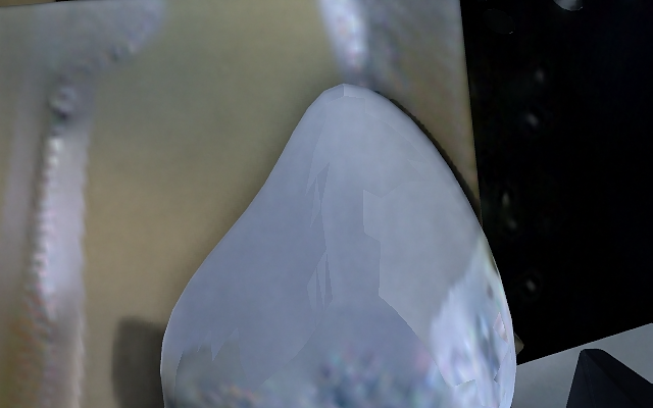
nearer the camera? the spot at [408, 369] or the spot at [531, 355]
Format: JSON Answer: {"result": "spot at [408, 369]"}
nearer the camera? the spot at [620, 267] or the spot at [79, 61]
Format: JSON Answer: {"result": "spot at [79, 61]"}
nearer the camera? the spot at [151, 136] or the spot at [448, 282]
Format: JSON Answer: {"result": "spot at [448, 282]"}
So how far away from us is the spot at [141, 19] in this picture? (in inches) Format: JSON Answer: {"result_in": 5.3}
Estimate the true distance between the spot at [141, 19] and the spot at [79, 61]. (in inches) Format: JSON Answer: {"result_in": 0.5}
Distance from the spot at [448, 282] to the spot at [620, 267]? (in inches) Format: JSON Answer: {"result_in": 15.2}
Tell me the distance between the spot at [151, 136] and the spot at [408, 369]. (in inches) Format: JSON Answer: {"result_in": 2.5}
